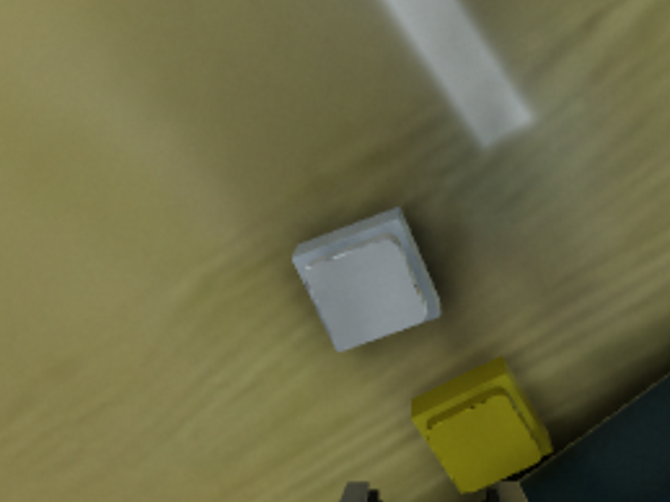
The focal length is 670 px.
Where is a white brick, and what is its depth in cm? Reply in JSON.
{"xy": [345, 272], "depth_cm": 17.7}
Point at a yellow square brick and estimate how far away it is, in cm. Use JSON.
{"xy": [492, 415], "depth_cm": 19.1}
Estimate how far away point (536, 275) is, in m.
0.194
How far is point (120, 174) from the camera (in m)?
0.183
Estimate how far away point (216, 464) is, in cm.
21.3
